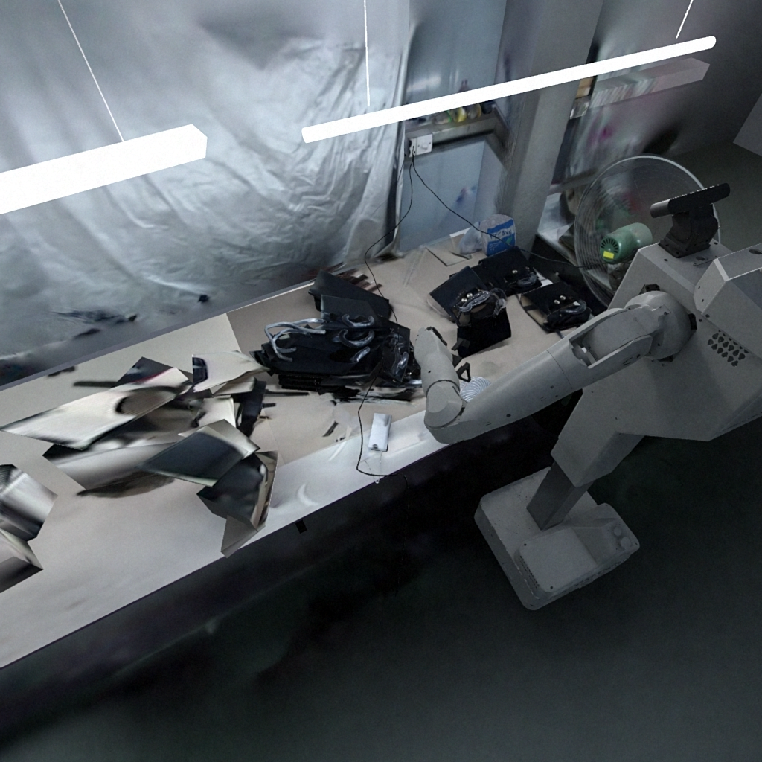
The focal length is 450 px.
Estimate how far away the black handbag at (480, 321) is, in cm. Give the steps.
Real span ≈ 22.9 cm
Endpoints: (456, 332), (506, 310)
Span in pixels = √((506 − 456)² + (332 − 310)²) = 55 px
Depth = focal length × real span ÷ span in pixels = 450 × 22.9 ÷ 55 = 187.4 cm
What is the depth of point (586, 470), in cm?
149.2
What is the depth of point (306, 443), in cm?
173.6
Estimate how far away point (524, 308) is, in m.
2.171
